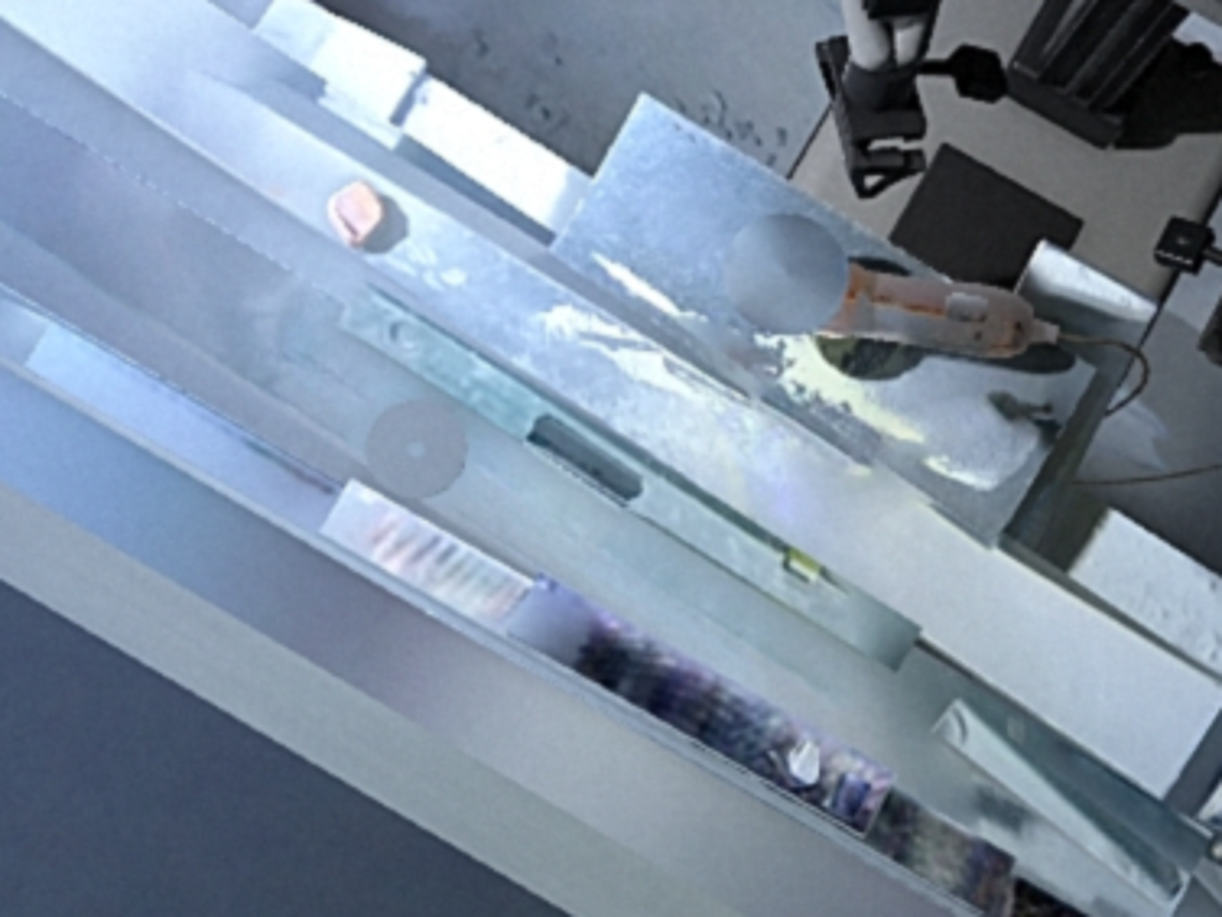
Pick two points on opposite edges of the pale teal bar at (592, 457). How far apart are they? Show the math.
Actual size ≈ 61.8 cm
Endpoints: (347, 304), (906, 654)
Size in pixels = √((906 - 347)² + (654 - 304)²) = 660 px
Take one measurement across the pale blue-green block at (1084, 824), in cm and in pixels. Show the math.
Actual size ≈ 26.7 cm
Endpoints: (943, 714), (1176, 895)
Size in pixels = √((1176 - 943)² + (895 - 714)²) = 295 px
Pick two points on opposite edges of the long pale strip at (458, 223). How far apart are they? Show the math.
Actual size ≈ 13.1 cm
Endpoints: (411, 295), (484, 185)
Size in pixels = √((484 - 411)² + (295 - 185)²) = 132 px
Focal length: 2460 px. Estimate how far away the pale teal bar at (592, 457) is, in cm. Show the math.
Depth = focal length · actual size / size in pixels = 2460 · 61.8 / 660 = 230.3 cm
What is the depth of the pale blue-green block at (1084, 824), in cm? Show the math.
Depth = focal length · actual size / size in pixels = 2460 · 26.7 / 295 = 222.7 cm
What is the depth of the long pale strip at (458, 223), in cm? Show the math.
Depth = focal length · actual size / size in pixels = 2460 · 13.1 / 132 = 244.1 cm
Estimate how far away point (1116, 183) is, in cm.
301.6
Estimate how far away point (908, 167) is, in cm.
202.5
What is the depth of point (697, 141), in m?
2.400
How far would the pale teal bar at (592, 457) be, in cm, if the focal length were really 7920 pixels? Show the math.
Depth = focal length · actual size / size in pixels = 7920 · 61.8 / 660 = 741.6 cm
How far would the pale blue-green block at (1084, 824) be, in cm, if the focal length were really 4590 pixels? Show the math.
Depth = focal length · actual size / size in pixels = 4590 · 26.7 / 295 = 415.4 cm
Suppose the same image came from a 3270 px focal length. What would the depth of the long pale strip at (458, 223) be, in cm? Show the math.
Depth = focal length · actual size / size in pixels = 3270 · 13.1 / 132 = 324.5 cm
